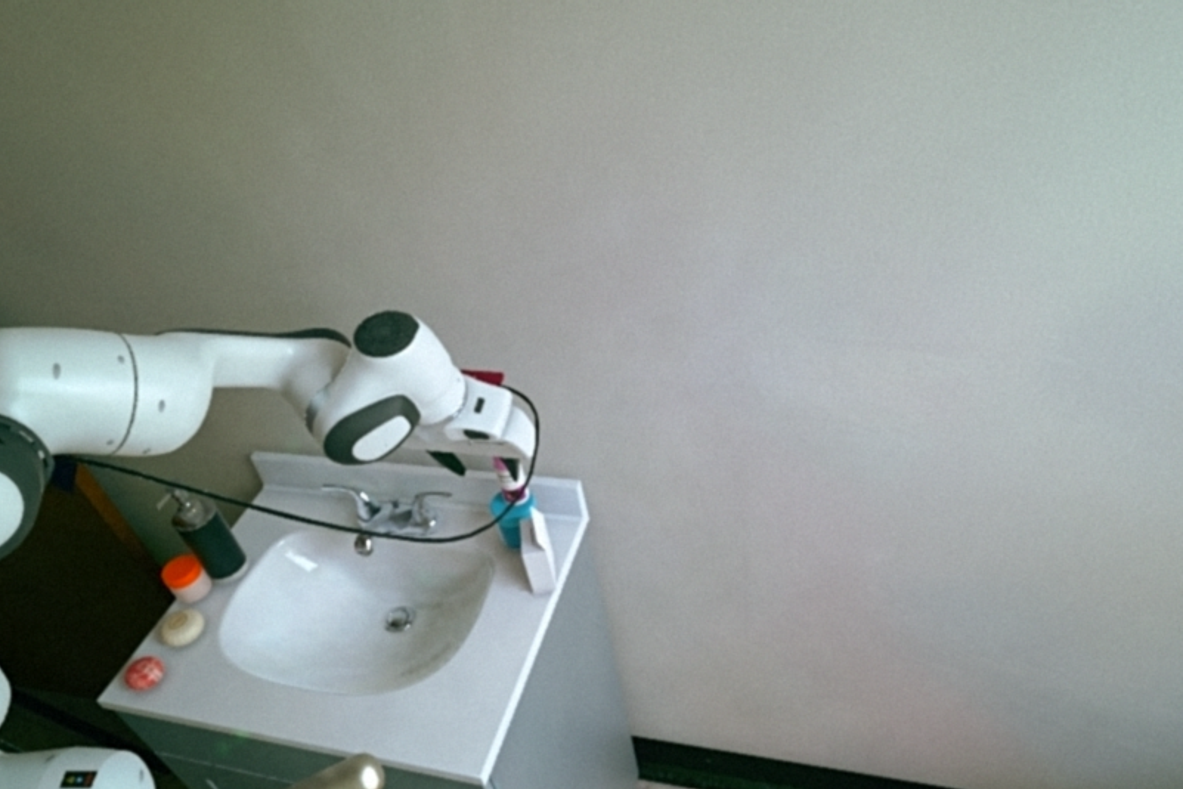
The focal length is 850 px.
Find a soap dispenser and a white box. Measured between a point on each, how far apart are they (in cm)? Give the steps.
Soap dispenser: pixel (216, 532), depth: about 130.1 cm
White box: pixel (544, 579), depth: about 123.5 cm
Difference in the image plane: about 51.2 cm
Depth difference = 130.1 - 123.5 = 6.6 cm
Straight-line distance = sqrt(difference in the image plane^2 + depth difference^2) = sqrt(51.2^2 + 6.6^2) = 51.6 cm
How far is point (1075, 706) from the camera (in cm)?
141.3
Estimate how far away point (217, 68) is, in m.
1.006
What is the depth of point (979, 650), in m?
1.377
